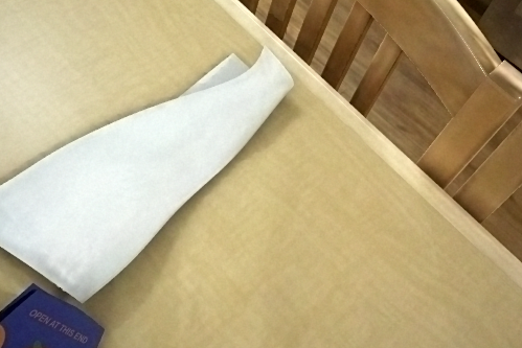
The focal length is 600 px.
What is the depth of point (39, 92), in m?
0.50
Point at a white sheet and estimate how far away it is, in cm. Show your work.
Location: (78, 225)
Edges: (16, 257), (273, 109)
Size in the image = √((273 − 16)² + (257 − 109)²) = 297 px
Actual size ≈ 22.7 cm
Distance = focal length × actual size / size in the image = 600 × 22.7 / 297 = 45.9 cm
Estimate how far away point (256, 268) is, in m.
0.46
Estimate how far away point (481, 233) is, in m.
0.50
